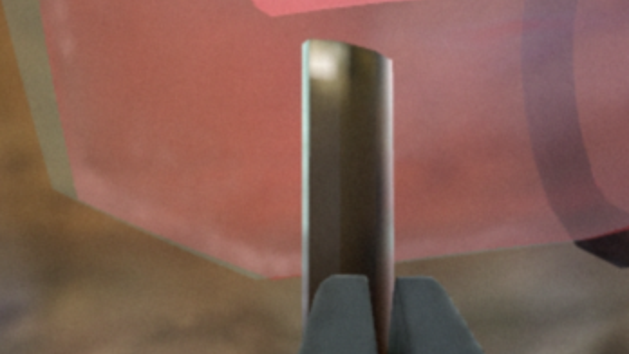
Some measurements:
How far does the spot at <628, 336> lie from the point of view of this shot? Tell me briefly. Looks like 19.7 cm.
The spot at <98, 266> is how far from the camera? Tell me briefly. 19.8 cm.
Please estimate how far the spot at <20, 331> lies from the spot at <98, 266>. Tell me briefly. About 1.6 cm, straight-line.
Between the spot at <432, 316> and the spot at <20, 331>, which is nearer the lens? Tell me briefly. The spot at <432, 316>, by the look of it.
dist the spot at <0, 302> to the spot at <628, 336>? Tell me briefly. That's roughly 9.4 cm.
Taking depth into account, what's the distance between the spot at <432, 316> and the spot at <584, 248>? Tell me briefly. Around 10.2 cm.
